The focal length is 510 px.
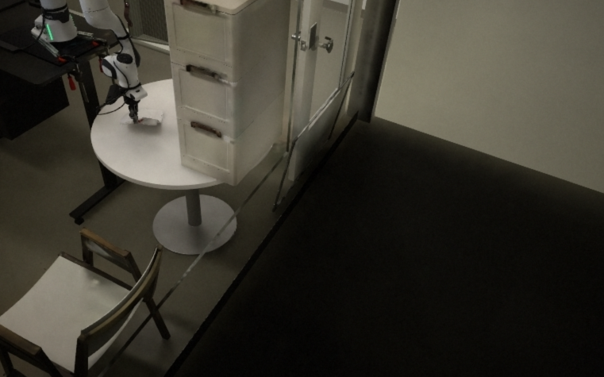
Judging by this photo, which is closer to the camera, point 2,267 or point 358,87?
point 2,267

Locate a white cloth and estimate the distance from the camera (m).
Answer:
(143, 117), 2.514 m

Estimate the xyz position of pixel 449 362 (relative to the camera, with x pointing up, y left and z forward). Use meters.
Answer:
(-0.877, -0.745, 2.569)

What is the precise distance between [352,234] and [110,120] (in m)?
1.537

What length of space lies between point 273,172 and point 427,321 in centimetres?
142.2

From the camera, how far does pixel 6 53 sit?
2.493m

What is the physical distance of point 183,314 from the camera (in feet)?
8.660

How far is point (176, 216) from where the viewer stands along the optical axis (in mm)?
3111

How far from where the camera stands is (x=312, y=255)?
2.996 metres

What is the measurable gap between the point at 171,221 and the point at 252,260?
592 millimetres

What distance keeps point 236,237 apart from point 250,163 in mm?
821

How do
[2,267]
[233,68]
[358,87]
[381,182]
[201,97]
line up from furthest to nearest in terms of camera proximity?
[358,87], [381,182], [2,267], [201,97], [233,68]

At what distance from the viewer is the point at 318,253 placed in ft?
9.887

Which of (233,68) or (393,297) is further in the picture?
(393,297)

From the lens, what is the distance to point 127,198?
3207 mm

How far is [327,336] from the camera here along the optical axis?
261.9cm

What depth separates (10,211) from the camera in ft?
10.008

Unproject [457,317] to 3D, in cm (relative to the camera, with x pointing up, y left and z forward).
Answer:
(-70.3, -84.5, 276.7)
